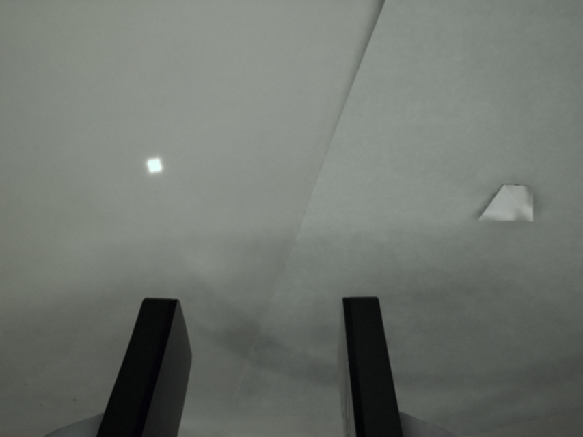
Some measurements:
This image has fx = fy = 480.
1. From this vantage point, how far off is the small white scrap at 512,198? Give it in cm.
14.3 cm.
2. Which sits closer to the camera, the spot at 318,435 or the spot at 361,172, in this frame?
The spot at 361,172.
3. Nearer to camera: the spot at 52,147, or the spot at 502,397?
The spot at 52,147.
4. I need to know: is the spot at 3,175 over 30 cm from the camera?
No.
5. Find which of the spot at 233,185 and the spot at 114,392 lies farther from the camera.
The spot at 233,185.
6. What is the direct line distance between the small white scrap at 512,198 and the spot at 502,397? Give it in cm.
12.2 cm.
